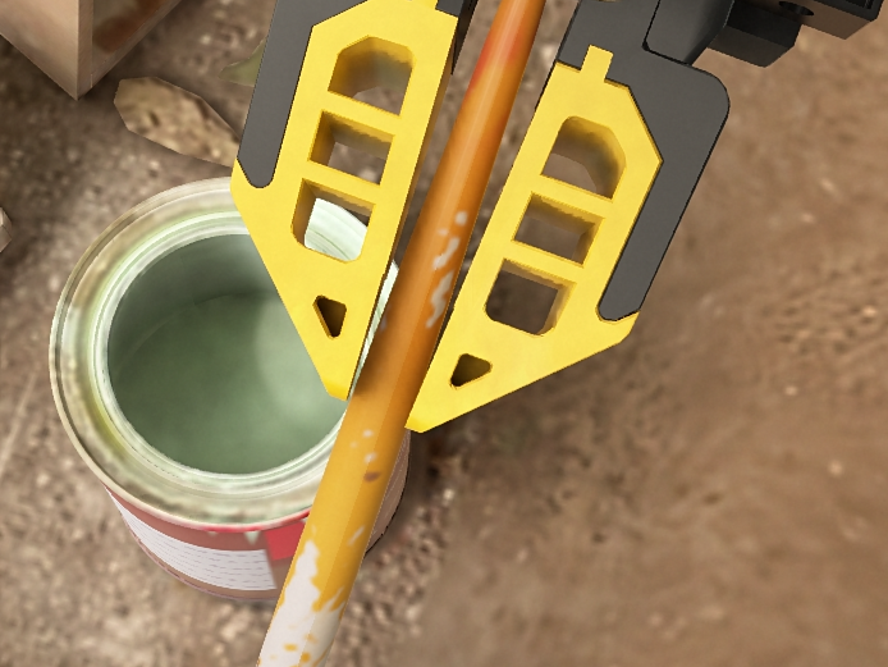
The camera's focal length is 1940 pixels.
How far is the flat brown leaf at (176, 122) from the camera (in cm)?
84.1
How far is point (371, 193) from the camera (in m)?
0.28
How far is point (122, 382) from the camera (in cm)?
74.6
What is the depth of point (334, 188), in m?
0.28
